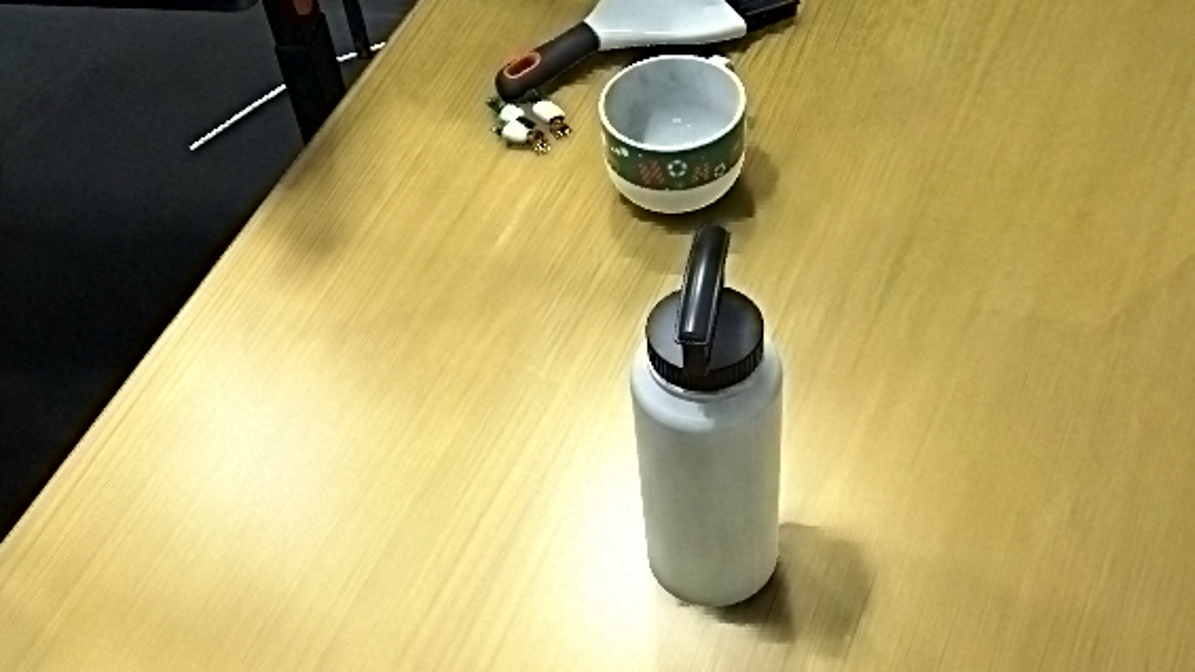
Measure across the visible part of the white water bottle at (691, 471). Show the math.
True size: about 8.8 cm
Edge pixels: (638, 473), (779, 468)
Size in pixels = sqrt((779 - 638)^2 + (473 - 468)^2) = 141 px
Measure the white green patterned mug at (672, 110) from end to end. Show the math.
True size: about 13.5 cm
Edge pixels: (672, 55), (672, 212)
Size in pixels = 212 - 55 = 157 px
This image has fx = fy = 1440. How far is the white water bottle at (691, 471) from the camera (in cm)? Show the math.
Distance from the camera = focal length * true size / size in pixels = 1440 * 8.8 / 141 = 89.9 cm
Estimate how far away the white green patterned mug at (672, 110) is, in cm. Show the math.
Distance from the camera = focal length * true size / size in pixels = 1440 * 13.5 / 157 = 123.8 cm
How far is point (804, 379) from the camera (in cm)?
109.5
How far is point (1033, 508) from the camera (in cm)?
100.6
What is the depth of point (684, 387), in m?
0.816
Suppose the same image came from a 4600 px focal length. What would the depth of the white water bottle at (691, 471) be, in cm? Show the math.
Distance from the camera = focal length * true size / size in pixels = 4600 * 8.8 / 141 = 287.1 cm
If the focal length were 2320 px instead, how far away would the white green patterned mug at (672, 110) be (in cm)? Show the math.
Distance from the camera = focal length * true size / size in pixels = 2320 * 13.5 / 157 = 199.5 cm
